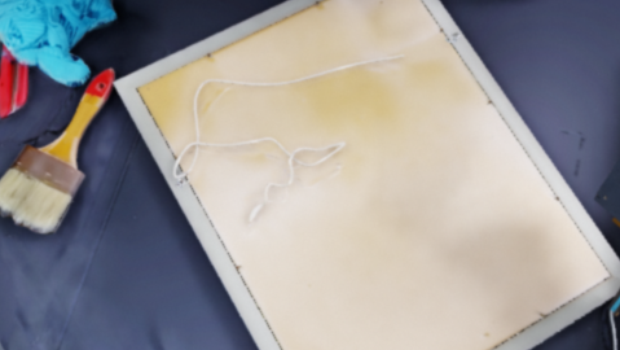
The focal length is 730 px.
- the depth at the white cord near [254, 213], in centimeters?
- around 80.3 cm
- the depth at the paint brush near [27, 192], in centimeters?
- around 81.0 cm
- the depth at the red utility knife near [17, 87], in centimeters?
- around 86.1 cm
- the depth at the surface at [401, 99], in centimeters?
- around 85.8 cm
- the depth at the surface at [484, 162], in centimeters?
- around 83.4 cm
